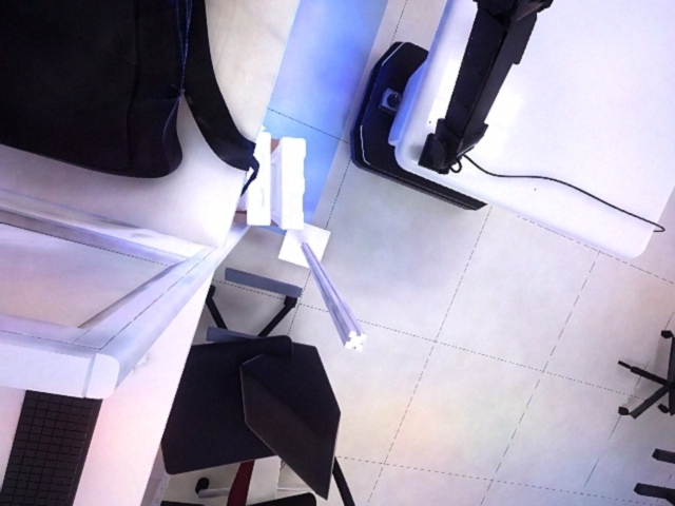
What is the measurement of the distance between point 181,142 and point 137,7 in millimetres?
220

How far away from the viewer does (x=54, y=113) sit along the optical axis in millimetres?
437

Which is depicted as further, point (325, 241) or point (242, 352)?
point (325, 241)

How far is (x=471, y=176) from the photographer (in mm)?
708

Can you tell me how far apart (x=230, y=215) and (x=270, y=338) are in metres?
0.541

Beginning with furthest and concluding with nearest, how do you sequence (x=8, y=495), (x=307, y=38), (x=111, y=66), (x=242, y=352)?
1. (x=307, y=38)
2. (x=242, y=352)
3. (x=8, y=495)
4. (x=111, y=66)

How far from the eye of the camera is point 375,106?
1233 millimetres

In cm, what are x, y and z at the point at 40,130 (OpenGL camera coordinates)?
(-44.1, 18.2, -44.6)

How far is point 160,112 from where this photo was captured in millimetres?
481

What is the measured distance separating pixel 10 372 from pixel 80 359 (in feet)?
0.134

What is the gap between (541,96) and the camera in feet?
2.314

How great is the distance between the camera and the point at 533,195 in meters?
0.748

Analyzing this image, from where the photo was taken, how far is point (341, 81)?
1329 mm

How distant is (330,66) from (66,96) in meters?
1.117

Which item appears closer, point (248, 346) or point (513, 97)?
point (513, 97)

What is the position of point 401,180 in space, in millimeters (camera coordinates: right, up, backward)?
(284, 322, -1339)

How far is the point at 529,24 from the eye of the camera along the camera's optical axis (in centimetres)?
34.1
